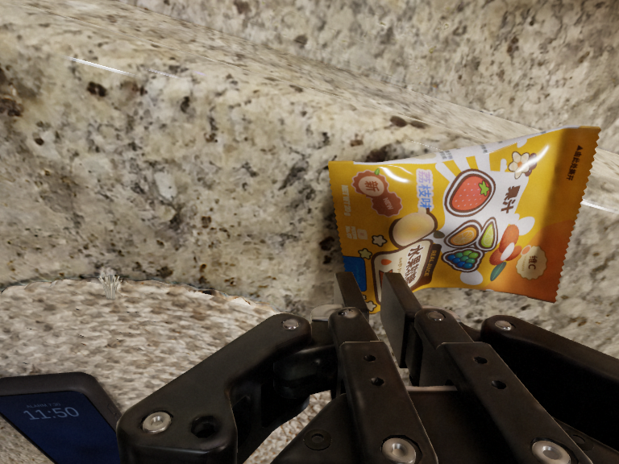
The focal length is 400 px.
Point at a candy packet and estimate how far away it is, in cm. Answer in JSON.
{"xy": [409, 203], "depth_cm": 17.5}
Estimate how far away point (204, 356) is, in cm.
26.7
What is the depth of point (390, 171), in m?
0.174
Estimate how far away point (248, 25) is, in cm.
25.4
